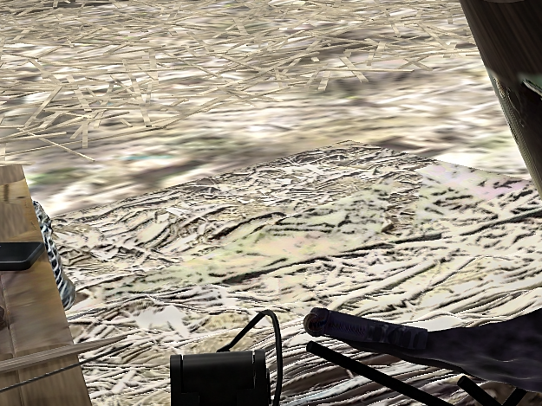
Which is the more distant of the smartphone at (21, 261) and the long wooden stick at (3, 369)?
the smartphone
I want to know how far the folding stool at (540, 344) is from the camera. [m] No need to be exact.
2.1 m
How far is the folding stool at (540, 344) to the smartphone at (21, 261)? [m] No need to be exact.
0.7 m
So which is further, the point at (19, 365) or the point at (537, 312)?
the point at (537, 312)
